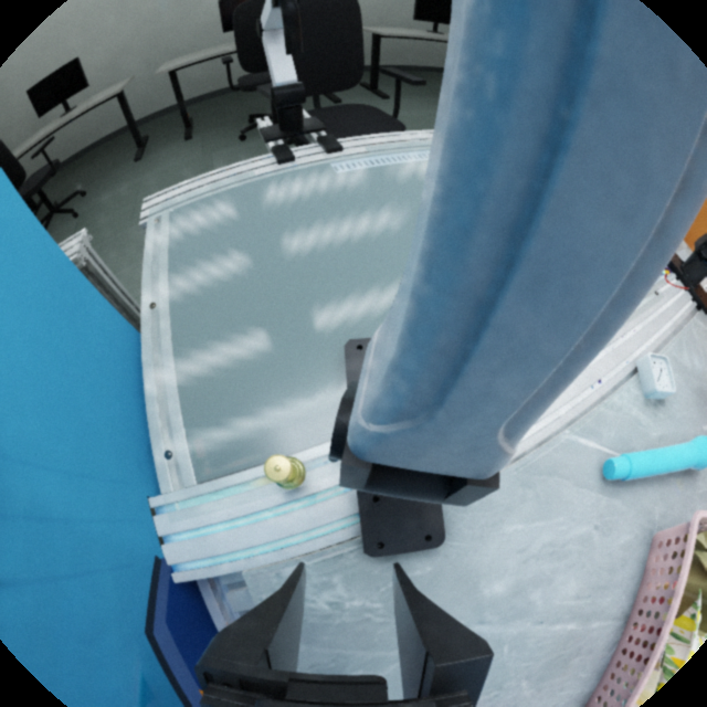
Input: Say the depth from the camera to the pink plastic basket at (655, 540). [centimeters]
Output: Roughly 20 cm from the viewpoint.
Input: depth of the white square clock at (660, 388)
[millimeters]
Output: Its depth is about 271 mm.
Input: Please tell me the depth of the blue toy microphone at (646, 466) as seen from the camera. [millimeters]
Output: 220 mm from the camera.
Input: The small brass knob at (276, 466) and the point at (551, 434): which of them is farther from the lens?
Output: The point at (551, 434) is further.
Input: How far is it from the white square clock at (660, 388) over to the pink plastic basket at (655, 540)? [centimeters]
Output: They're about 20 cm apart.
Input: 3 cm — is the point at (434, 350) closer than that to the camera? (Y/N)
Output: N
